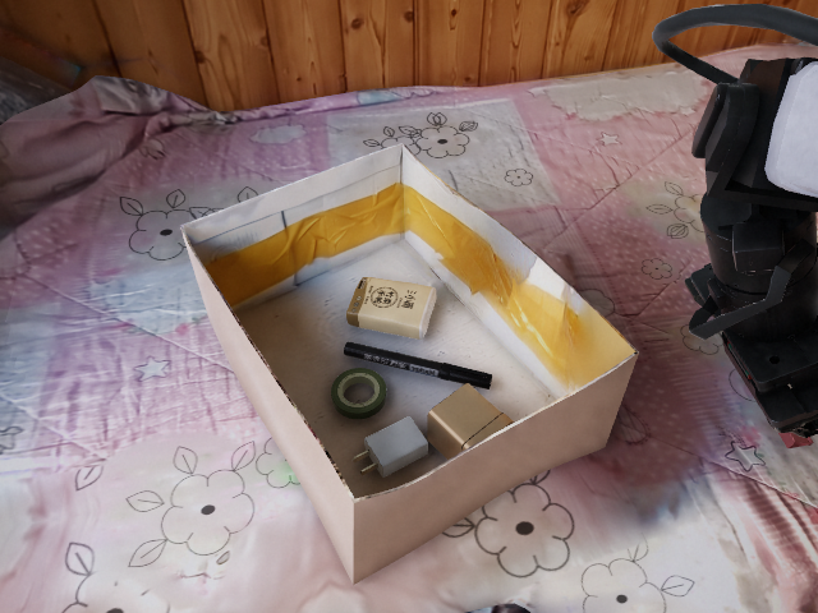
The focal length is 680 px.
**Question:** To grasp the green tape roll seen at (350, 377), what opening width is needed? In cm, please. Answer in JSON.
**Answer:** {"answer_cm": 4.8}

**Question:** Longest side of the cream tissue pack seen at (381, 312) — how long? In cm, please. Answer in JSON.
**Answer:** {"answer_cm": 7.6}

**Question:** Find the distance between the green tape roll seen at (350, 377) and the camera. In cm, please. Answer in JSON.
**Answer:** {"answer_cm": 59.8}

